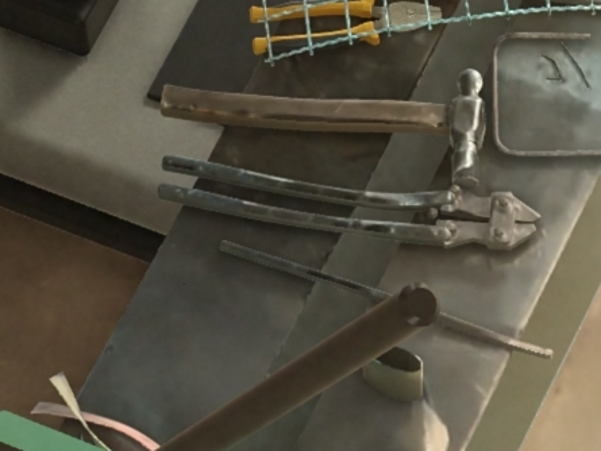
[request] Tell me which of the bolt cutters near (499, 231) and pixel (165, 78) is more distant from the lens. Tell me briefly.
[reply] I'd go with pixel (165, 78).
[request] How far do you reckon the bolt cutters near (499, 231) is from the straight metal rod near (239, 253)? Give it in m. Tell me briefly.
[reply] ~0.26 m
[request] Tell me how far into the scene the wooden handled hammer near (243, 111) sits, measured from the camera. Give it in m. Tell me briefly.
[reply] That's 4.60 m.
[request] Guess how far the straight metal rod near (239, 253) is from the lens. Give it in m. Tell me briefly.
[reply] 4.53 m.
